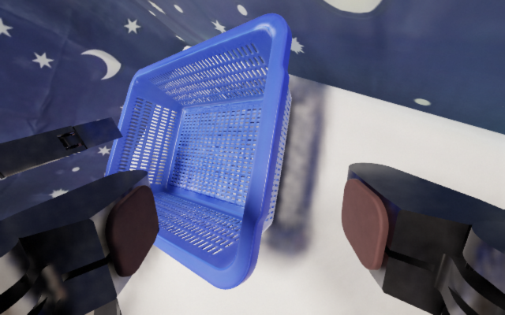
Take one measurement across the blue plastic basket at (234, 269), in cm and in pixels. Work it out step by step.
True size ≈ 26.0 cm
Opposite edges: (178, 261), (215, 36)
Apparent size = sqrt((215 - 178)^2 + (261 - 36)^2) = 228 px
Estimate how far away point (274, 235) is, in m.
0.251
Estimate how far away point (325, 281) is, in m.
0.207
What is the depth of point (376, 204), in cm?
6.3
